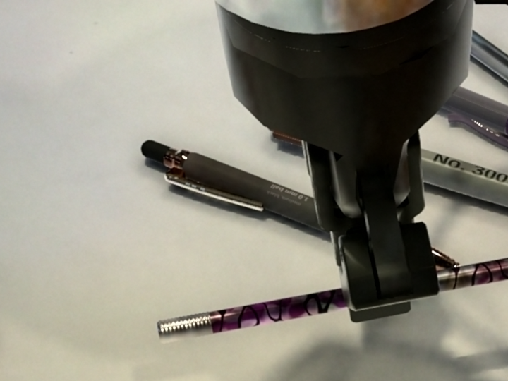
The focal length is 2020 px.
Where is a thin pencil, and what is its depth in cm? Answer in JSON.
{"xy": [255, 317], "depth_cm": 70.5}
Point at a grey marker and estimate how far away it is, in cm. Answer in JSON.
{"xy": [458, 171], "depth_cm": 77.7}
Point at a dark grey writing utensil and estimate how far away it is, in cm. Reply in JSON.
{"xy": [281, 199], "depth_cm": 77.6}
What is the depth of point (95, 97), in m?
0.828
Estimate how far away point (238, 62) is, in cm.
58.1
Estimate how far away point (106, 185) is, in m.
0.799
